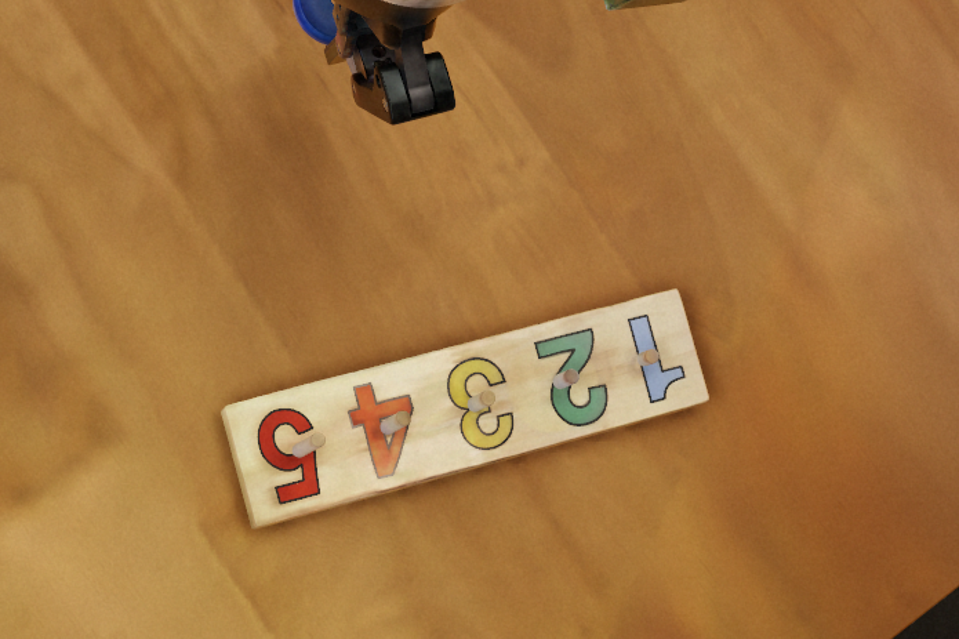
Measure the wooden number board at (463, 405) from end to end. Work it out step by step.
Physical size ~ 21.7 cm
Endpoints: (236, 468), (693, 343)
Size in pixels = sqrt((693 - 236)**2 + (468 - 343)**2) = 474 px
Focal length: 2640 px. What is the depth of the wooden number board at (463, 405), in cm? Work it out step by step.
Distance = focal length * physical size / size in pixels = 2640 * 21.7 / 474 = 120.9 cm
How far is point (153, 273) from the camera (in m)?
1.162
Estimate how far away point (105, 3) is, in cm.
117.7
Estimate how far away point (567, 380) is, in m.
1.162
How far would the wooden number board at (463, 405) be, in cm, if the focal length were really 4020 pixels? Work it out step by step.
Distance = focal length * physical size / size in pixels = 4020 * 21.7 / 474 = 184.0 cm
